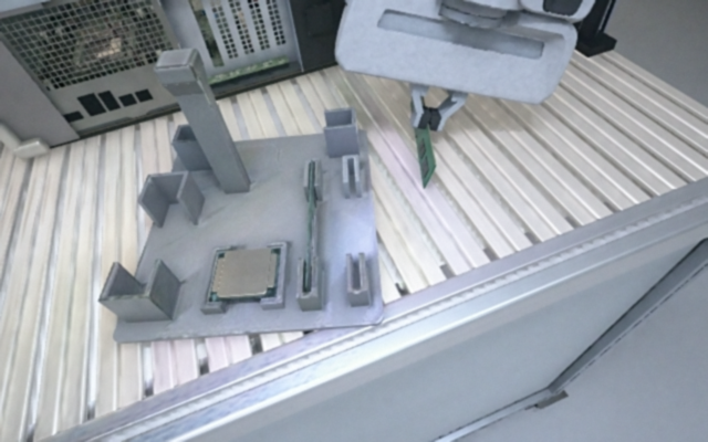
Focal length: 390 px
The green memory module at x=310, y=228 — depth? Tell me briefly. Close to 320mm.
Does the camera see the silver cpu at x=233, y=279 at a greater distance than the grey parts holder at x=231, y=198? no
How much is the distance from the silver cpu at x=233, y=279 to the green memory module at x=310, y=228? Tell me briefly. Approximately 72mm.
